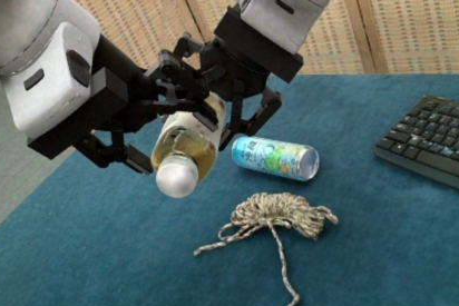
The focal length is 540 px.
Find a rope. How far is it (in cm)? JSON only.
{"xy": [292, 213], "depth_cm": 78.4}
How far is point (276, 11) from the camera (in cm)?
51.1
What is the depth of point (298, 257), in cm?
76.2
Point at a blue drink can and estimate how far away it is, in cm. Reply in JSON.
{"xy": [296, 160], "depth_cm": 84.2}
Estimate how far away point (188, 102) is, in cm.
53.7
